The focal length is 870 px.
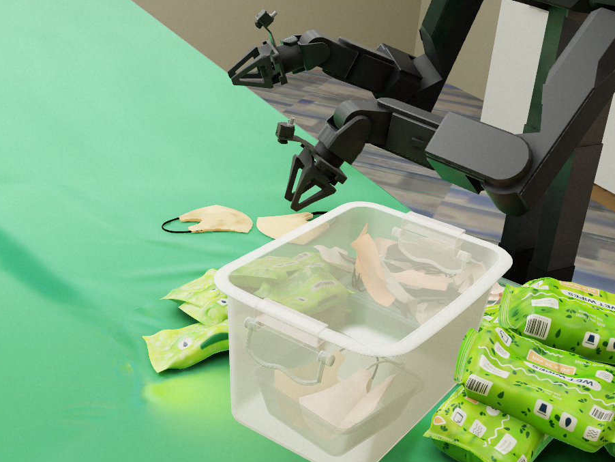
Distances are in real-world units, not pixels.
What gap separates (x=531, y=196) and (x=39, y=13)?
2.00 meters

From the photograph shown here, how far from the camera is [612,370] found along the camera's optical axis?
977 mm

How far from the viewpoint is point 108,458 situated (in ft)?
3.05

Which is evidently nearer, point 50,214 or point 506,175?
point 506,175

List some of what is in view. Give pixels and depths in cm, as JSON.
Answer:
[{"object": "tan mask", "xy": [217, 218], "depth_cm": 148.3}, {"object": "small wipes pack", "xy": [219, 314], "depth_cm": 114.7}, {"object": "large wipes pack", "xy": [583, 392], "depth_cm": 94.7}, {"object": "clear plastic bin", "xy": [317, 392], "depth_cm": 90.1}]

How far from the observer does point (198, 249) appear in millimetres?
1389

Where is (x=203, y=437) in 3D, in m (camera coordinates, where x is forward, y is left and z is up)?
(0.976, 0.116, -0.230)

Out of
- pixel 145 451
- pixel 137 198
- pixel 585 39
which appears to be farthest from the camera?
pixel 137 198

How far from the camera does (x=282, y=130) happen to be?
143.6cm

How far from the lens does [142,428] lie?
0.98 metres

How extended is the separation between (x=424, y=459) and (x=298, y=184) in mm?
613

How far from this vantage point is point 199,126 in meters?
1.93

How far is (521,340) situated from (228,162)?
0.88 meters

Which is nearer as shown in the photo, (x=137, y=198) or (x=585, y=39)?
(x=585, y=39)

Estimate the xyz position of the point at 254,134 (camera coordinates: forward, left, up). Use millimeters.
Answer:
(1913, 116, 213)

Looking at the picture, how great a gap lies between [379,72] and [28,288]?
88.8 cm

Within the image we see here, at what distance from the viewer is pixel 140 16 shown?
2.88 m

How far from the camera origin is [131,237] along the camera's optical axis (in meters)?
1.41
